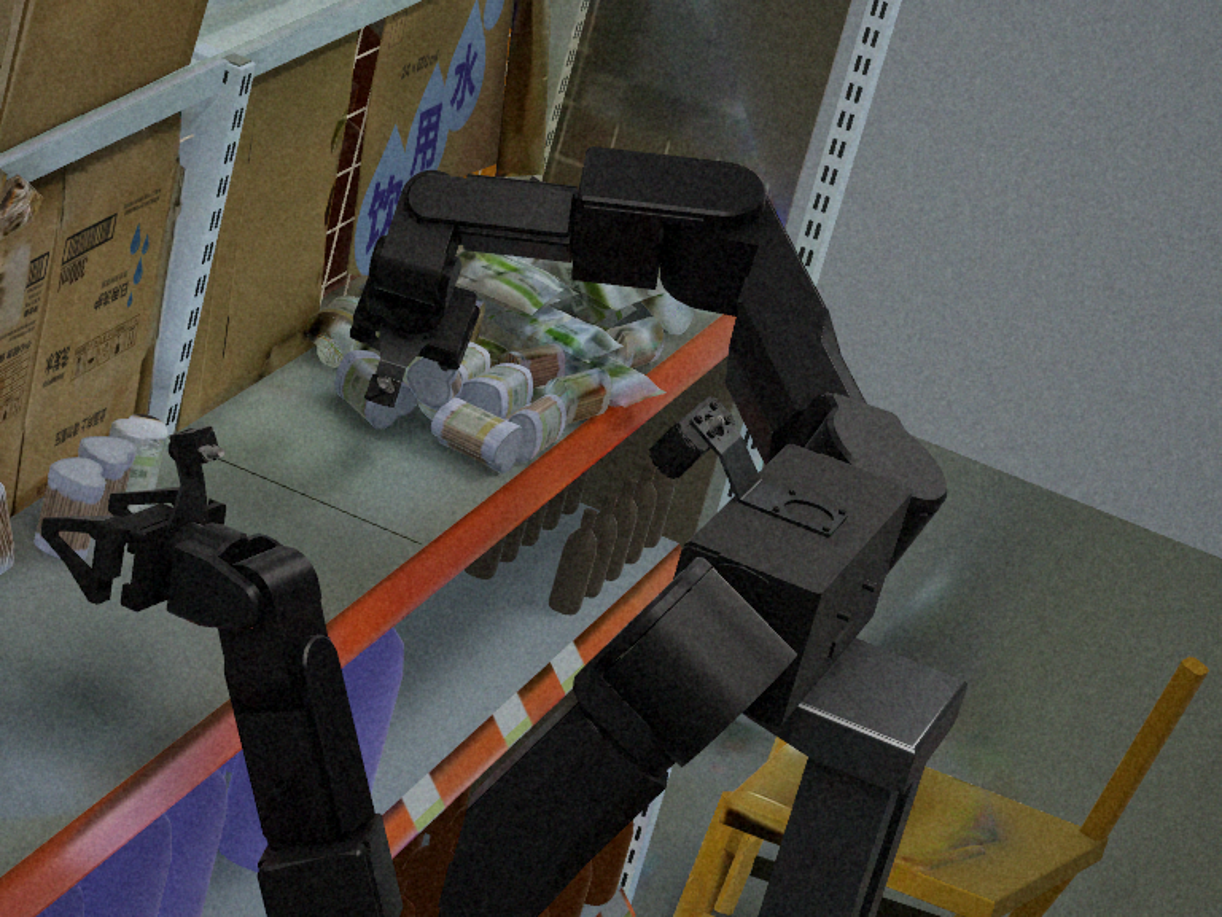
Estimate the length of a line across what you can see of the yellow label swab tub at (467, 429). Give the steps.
Physical span ≈ 4.7 cm
Edge pixels: (458, 450), (478, 407)
Span in the image = √((478 - 458)² + (450 - 407)²) = 47 px
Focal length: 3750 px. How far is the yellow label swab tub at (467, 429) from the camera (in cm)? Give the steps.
Distance from the camera = focal length × physical span / span in the image = 3750 × 4.7 / 47 = 375.0 cm
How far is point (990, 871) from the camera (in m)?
4.523
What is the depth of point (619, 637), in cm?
272.5
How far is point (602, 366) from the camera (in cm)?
385.0
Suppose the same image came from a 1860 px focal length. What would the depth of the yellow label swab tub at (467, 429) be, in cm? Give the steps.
Distance from the camera = focal length × physical span / span in the image = 1860 × 4.7 / 47 = 186.0 cm
